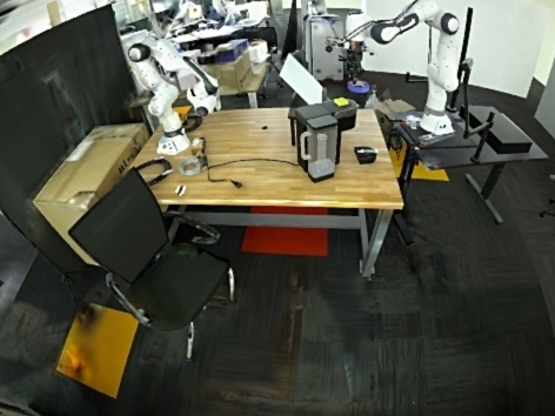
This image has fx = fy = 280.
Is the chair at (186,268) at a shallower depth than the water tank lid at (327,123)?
Nope.

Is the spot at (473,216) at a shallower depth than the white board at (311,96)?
Nope.

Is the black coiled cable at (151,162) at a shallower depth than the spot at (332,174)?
Nope.

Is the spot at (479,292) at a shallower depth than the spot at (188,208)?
Yep.

